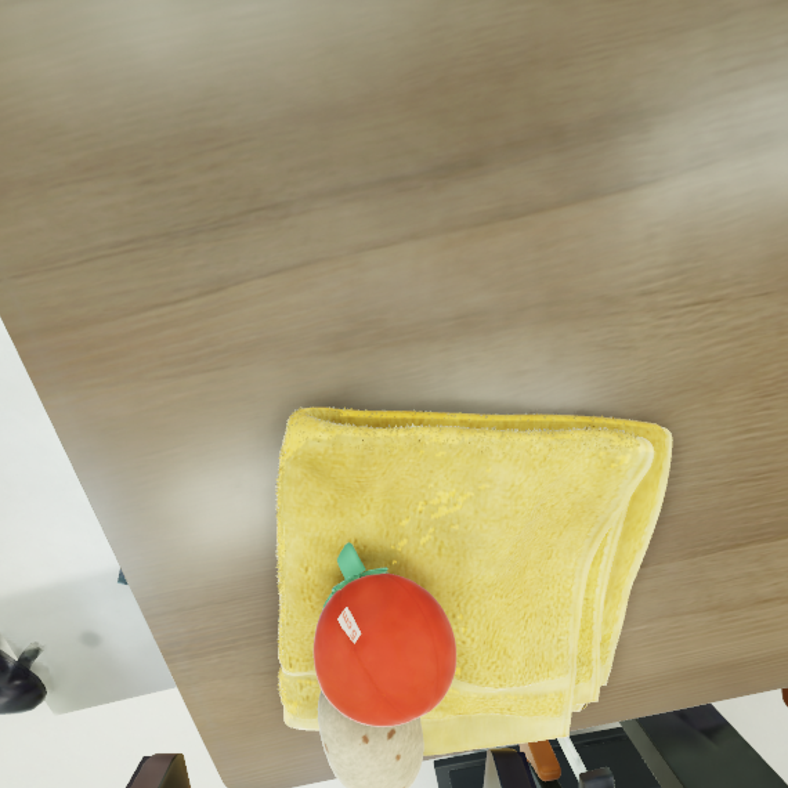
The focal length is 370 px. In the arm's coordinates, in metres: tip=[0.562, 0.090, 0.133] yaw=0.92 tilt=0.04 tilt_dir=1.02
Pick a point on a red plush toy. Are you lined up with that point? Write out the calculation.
Red plush toy: at (369, 647)
Going straight down, the gripper lands at: (347, 640)
Gap right in the picture ≈ 0.007 m
Gap up in the picture ≈ 0.000 m
Picture right, in the arm's axes = (cos(yaw), sin(yaw)) = (cos(0.92), sin(0.92)) = (0.606, 0.796)
Picture up, in the arm's axes = (-sin(yaw), cos(yaw)) = (-0.796, 0.606)
Move = gap right × picture right + gap up × picture up = 0.007 × (0.606, 0.796) + 0.000 × (-0.796, 0.606) = (0.004, 0.006) m
New position = tip + move = (0.562, 0.090) + (0.004, 0.006) = (0.566, 0.096) m
Distance to move = √(0.004² + 0.006²) = 0.007 m
Lined up (within 0.02 m)? 0.007 < 0.02, so yes
